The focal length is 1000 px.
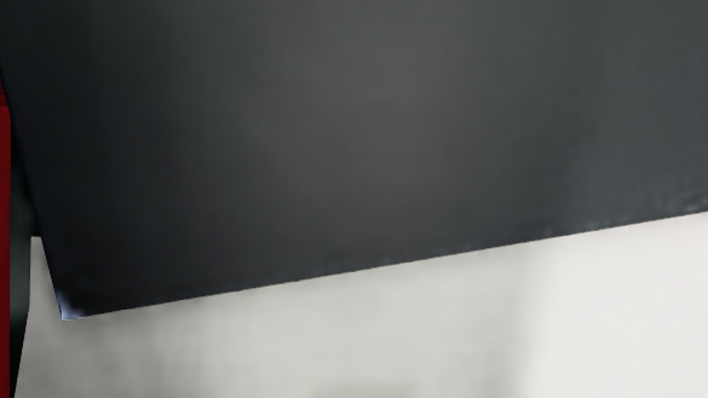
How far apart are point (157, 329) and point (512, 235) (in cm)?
6.0

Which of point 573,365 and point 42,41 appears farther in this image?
point 573,365

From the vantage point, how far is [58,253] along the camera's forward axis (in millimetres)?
152

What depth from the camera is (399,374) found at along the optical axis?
0.572 feet

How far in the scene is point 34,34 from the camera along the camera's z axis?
139 millimetres

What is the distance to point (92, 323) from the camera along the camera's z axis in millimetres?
161

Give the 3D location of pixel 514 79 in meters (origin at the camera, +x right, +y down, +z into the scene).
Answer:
(0.025, -0.018, 0.154)

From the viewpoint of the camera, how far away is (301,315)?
0.167 m

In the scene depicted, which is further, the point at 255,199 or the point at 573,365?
the point at 573,365

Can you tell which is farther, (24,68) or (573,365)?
(573,365)

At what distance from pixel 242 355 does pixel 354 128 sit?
0.044 m

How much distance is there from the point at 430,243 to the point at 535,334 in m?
0.029

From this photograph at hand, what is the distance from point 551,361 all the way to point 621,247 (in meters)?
0.024

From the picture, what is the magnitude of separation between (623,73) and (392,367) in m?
0.063

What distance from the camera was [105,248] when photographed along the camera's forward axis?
153 millimetres

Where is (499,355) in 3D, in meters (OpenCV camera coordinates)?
(0.026, 0.028, 0.176)

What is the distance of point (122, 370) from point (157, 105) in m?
0.048

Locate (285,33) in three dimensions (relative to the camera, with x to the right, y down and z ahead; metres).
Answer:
(-0.010, -0.024, 0.145)

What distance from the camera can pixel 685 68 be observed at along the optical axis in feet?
0.518

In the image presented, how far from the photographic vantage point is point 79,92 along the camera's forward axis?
0.470 feet

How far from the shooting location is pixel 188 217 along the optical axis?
6.03 inches
